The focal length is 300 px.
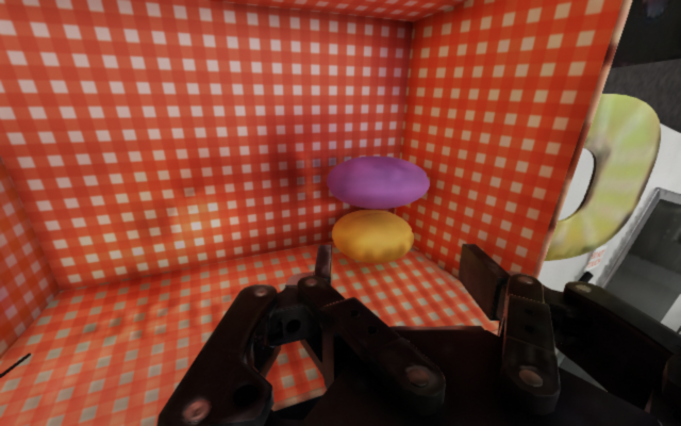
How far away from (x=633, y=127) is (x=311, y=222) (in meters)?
0.172

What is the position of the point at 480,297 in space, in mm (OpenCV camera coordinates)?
(65, 39, 141)

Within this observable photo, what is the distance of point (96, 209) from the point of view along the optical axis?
158 millimetres

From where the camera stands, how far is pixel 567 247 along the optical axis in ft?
0.508

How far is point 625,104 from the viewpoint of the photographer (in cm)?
12.7

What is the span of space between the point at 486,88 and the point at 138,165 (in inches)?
7.23

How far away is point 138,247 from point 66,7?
115mm

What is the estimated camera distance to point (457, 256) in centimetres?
19.4

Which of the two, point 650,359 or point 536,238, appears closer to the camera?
point 650,359

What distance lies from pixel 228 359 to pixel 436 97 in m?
0.170

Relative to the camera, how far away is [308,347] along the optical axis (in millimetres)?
115

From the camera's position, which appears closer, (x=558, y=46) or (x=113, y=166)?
(x=558, y=46)

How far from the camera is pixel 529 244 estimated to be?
0.156m

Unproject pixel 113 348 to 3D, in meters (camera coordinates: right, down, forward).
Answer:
(-0.105, 0.063, 0.140)

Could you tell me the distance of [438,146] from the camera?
18.6 centimetres

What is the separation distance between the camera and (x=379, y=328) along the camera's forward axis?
0.086 metres

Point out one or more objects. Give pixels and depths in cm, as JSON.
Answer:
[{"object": "plush plum", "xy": [399, 181], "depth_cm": 16.3}, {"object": "plush lemon", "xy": [395, 232], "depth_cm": 18.5}]

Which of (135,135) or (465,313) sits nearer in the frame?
(135,135)
